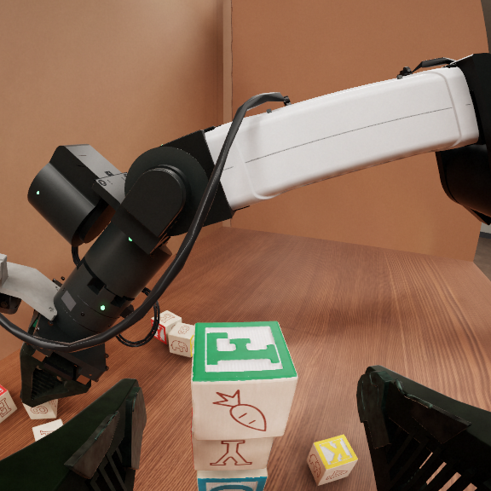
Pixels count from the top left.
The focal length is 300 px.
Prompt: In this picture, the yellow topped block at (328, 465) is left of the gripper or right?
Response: right

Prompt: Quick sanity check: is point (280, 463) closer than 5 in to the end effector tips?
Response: no

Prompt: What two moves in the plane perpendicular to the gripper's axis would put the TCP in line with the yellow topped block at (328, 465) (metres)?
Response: right by 0.077 m, down by 0.152 m

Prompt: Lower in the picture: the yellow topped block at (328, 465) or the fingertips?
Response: the yellow topped block at (328, 465)

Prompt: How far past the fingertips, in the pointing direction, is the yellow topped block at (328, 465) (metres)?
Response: 0.053 m

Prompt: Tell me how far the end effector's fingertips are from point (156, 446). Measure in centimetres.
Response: 21.7 cm

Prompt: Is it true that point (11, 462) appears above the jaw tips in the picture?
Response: no

